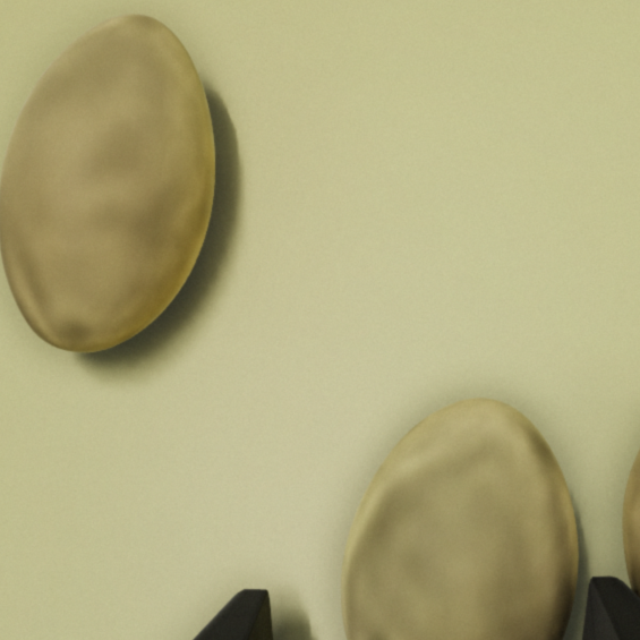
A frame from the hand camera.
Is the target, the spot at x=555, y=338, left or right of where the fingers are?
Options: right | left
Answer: right
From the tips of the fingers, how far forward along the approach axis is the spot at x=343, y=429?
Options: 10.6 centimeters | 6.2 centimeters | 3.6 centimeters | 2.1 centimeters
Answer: 2.1 centimeters
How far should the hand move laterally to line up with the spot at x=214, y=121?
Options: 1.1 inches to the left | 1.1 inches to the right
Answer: 1.1 inches to the left
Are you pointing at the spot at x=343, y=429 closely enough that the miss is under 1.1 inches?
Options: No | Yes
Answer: Yes
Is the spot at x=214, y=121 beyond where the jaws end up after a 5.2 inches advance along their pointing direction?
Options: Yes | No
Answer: No
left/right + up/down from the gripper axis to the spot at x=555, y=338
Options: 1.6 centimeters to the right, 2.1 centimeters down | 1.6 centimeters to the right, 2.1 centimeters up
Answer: 1.6 centimeters to the right, 2.1 centimeters up
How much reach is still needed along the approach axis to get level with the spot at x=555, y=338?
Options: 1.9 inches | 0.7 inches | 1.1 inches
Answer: 1.1 inches
